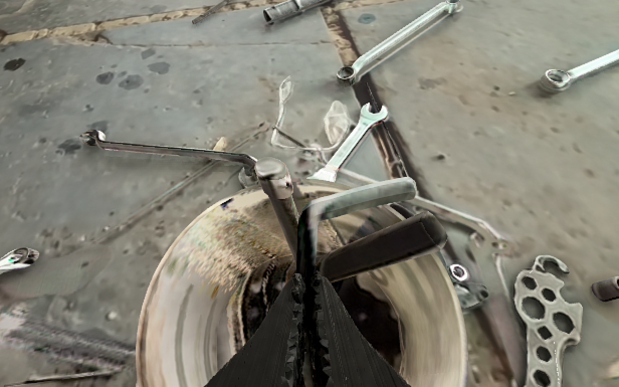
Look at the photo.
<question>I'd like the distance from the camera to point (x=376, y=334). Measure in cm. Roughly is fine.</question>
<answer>Roughly 19 cm from the viewpoint.</answer>
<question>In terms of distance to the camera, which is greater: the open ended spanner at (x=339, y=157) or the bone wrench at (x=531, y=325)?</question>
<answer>Farther: the open ended spanner</answer>
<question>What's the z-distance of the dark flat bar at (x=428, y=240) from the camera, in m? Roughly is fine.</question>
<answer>Approximately 0.12 m.</answer>
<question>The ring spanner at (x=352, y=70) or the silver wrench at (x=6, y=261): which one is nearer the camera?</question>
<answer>The silver wrench is the nearer one.</answer>
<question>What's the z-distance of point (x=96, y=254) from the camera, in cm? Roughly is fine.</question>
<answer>I'd say 30 cm.</answer>
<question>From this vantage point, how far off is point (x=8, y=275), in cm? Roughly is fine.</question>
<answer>Depth: 29 cm.</answer>
